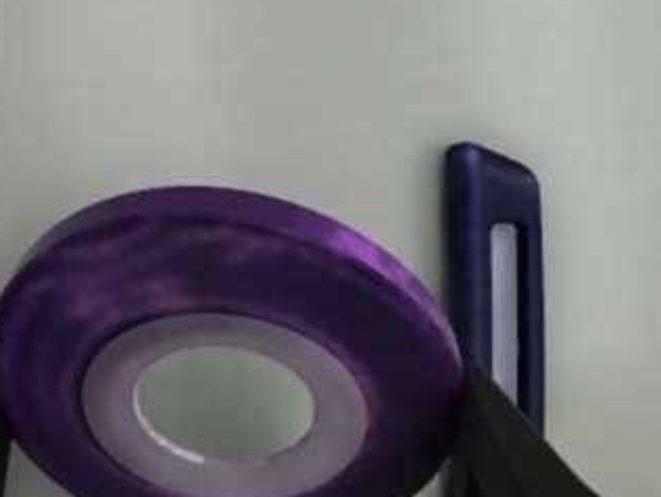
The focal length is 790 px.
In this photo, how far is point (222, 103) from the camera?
184 millimetres

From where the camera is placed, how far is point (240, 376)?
0.186 meters

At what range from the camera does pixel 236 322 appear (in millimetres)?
98

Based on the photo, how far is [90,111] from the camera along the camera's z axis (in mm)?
174

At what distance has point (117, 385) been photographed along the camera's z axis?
0.350 ft

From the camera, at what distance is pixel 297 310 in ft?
0.319

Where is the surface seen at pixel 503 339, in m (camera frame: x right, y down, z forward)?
(0.045, 0.024, 0.201)

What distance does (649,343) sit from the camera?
0.227 m

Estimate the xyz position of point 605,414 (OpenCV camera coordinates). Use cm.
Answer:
(8.1, 5.0, 22.2)

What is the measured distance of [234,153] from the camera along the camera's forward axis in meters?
0.185
